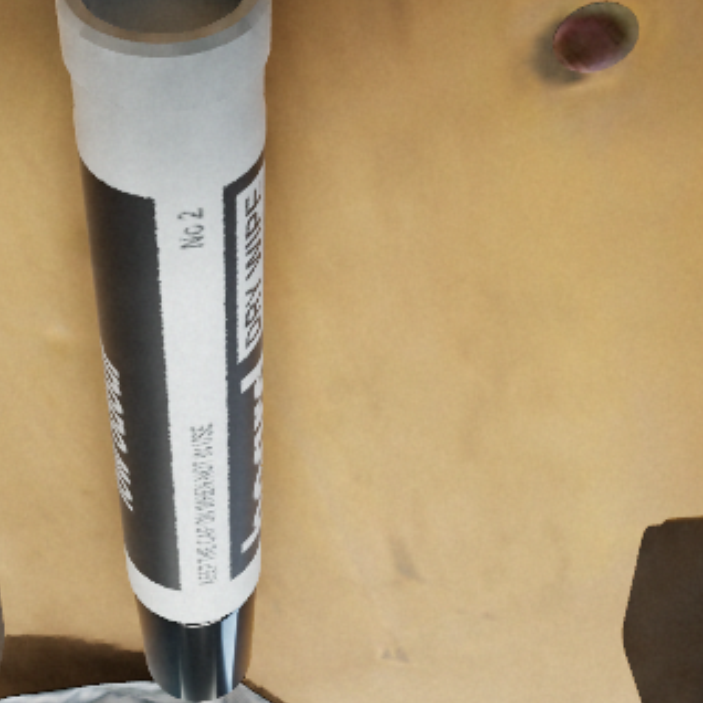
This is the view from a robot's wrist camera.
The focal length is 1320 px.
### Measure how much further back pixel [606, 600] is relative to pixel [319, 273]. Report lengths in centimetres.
Approximately 6.3 cm.

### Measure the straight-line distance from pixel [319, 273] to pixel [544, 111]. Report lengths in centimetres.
Straight line: 3.2 cm.

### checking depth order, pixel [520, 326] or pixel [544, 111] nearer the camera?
Pixel [544, 111], I think.

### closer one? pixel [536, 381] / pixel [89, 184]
The closer one is pixel [89, 184].

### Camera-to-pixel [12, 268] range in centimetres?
About 14.5 cm from the camera.

